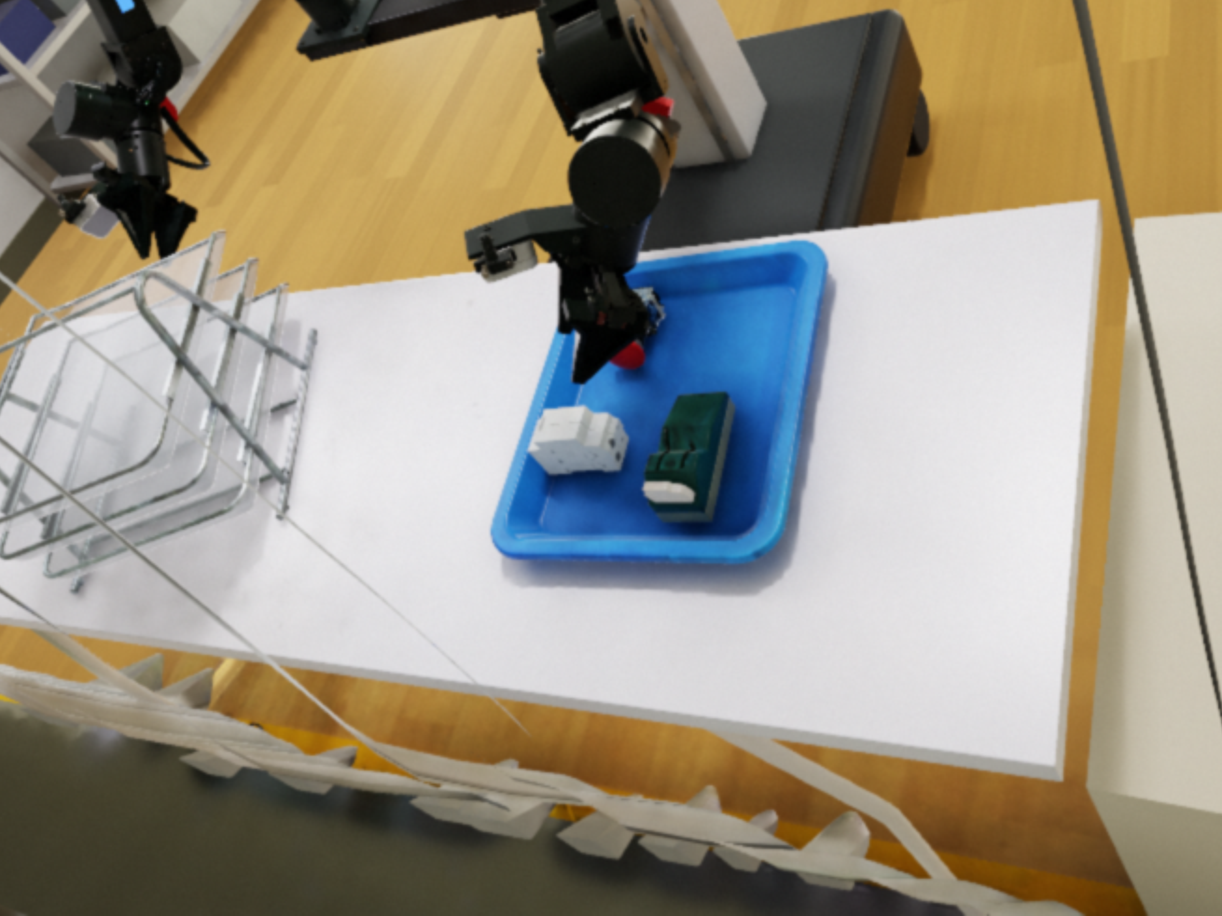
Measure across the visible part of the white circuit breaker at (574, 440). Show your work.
Actual span: about 8.2 cm
Opposite edges: (531, 440), (628, 440)
Apparent span = 628 - 531 = 97 px
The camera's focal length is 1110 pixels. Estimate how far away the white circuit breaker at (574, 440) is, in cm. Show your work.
Distance = focal length * actual span / apparent span = 1110 * 8.2 / 97 = 93.8 cm
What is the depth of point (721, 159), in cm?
178.7
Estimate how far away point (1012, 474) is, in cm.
75.8
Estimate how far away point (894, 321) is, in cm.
88.7
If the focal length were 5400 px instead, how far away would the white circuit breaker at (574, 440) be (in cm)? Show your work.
Distance = focal length * actual span / apparent span = 5400 * 8.2 / 97 = 456.5 cm
